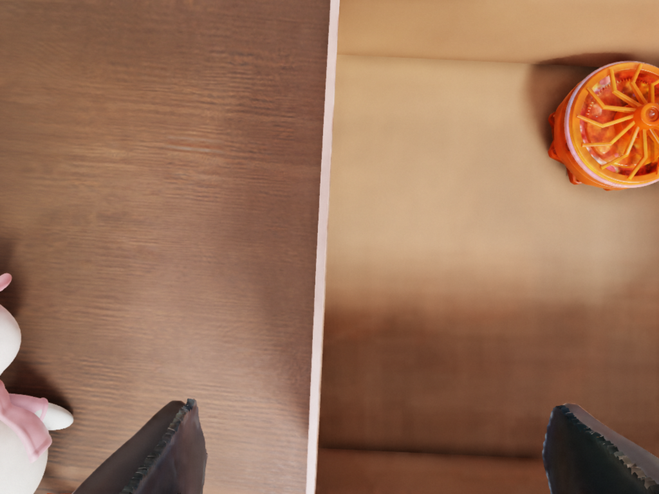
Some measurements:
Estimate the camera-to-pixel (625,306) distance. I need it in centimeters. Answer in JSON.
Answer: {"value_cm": 22.0}
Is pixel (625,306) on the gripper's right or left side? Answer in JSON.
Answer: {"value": "right"}
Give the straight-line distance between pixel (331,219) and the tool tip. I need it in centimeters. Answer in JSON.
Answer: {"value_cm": 14.2}
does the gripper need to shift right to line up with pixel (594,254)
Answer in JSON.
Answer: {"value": true}
